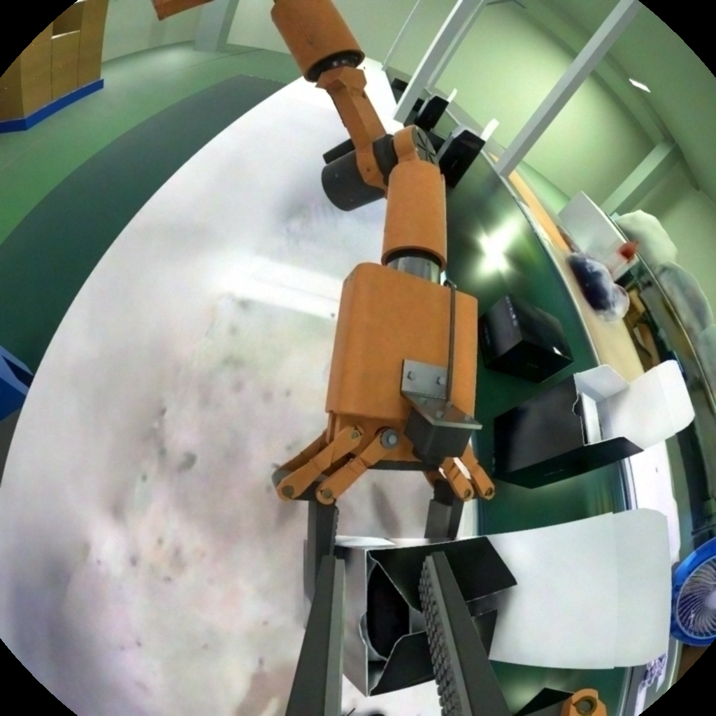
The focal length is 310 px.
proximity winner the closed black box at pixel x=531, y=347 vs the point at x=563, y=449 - The point at x=563, y=449
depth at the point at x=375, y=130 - 22.5cm
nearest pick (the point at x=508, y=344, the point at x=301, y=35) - The point at x=301, y=35
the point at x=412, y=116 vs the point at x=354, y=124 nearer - The point at x=354, y=124
